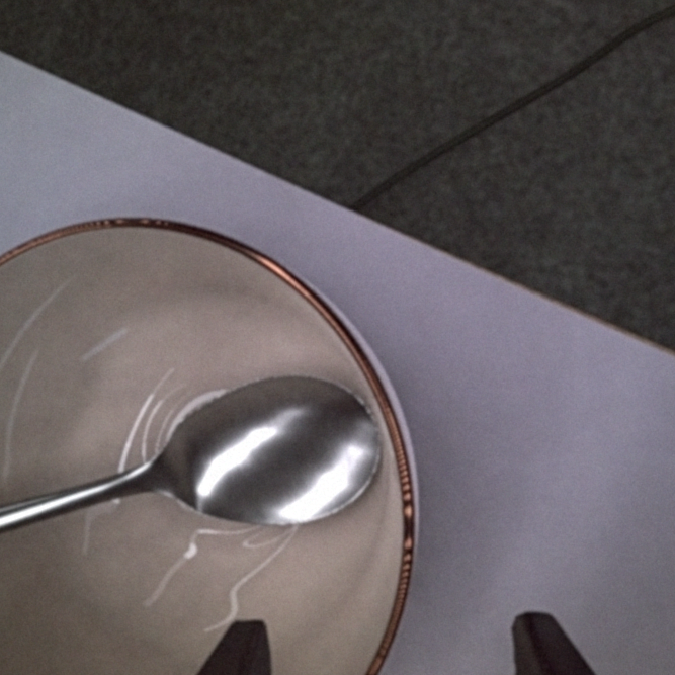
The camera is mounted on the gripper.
Please give distance of the silver metal spoon @ 319,429 from the spot at 399,573. [cm]
The distance from the silver metal spoon @ 319,429 to the spot at 399,573 is 5.0 centimetres.
Judging by depth only, is the silver metal spoon @ 319,429 nearer to the viewer than the spot at 589,31? (Y/N)
Y
From where this photo was taken, how far away is the spot at 294,357 in cm?
The spot at 294,357 is at a depth of 16.8 centimetres.
Any idea how far the spot at 294,357 is from the spot at 71,140 in cm?
The estimated distance from the spot at 71,140 to the spot at 294,357 is 10.5 centimetres.
What's the distance to the spot at 399,573 from the camera position in cm?
The estimated depth of the spot at 399,573 from the camera is 11.3 centimetres.
